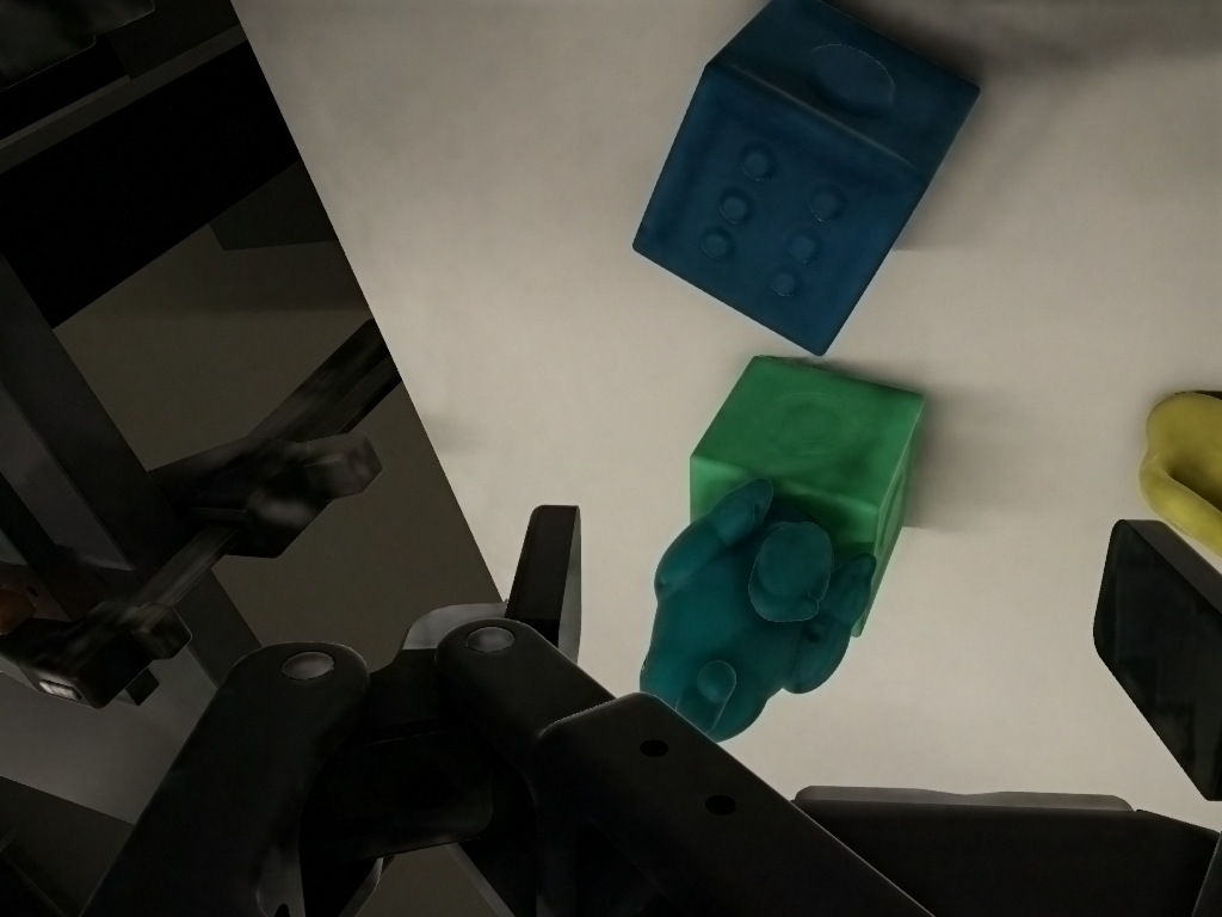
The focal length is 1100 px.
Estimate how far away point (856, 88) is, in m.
0.24
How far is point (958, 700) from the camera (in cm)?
40.2
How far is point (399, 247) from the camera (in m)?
0.39
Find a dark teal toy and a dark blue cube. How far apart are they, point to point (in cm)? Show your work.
Dark teal toy: at (717, 623), depth: about 27.7 cm
Dark blue cube: at (845, 114), depth: about 24.0 cm
Gap in the image plane: about 11.9 cm
Depth gap = 27.7 - 24.0 = 3.7 cm
Distance = sqrt(gap in the image plane^2 + depth gap^2) = sqrt(11.9^2 + 3.7^2) = 12.5 cm
